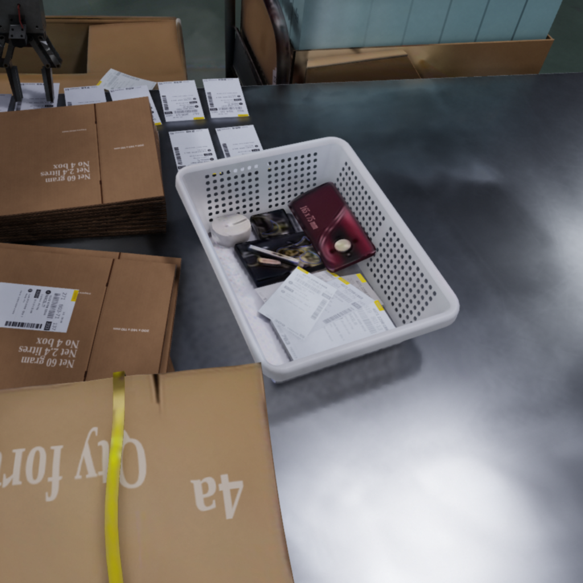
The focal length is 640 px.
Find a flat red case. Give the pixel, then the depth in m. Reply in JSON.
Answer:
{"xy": [329, 221], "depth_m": 1.066}

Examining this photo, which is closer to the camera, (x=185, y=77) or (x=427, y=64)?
(x=427, y=64)

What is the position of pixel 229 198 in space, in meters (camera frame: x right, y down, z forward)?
(-0.111, -0.167, 1.138)

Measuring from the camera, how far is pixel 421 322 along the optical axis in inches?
33.88

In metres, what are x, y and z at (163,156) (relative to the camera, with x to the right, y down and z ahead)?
(-0.239, -0.252, 1.188)

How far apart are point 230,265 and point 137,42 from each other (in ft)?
3.306

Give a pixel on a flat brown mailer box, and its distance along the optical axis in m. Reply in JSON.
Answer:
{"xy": [57, 177], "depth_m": 1.024}

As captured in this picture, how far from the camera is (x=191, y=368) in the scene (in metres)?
0.916

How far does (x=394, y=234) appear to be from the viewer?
3.689 ft

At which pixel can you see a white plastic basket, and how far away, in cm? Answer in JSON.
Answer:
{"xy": [191, 183], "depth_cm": 100.5}

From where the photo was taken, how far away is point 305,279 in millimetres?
1015

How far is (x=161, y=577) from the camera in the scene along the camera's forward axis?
1.674 feet

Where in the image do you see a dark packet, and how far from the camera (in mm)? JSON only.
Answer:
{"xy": [268, 225], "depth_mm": 1078}

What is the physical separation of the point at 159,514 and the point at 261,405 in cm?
13.6

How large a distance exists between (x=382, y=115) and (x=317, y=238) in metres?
0.421

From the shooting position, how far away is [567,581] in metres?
0.786

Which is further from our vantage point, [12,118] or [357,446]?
[12,118]

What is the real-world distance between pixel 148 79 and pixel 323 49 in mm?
510

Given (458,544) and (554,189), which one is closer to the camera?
(458,544)

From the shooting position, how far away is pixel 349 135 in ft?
4.211

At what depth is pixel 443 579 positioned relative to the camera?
77.2 centimetres
